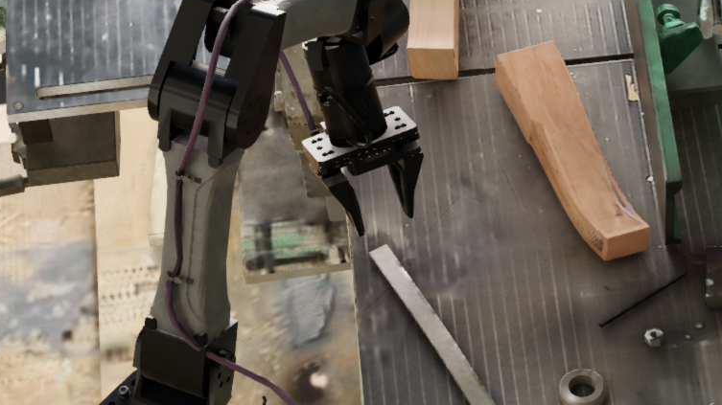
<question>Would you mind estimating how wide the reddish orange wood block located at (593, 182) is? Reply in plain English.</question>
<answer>Close to 6 centimeters.</answer>
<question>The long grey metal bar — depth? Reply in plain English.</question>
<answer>Roughly 343 centimeters.</answer>
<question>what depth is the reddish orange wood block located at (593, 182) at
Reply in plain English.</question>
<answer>It's roughly 347 centimeters from the lens.</answer>
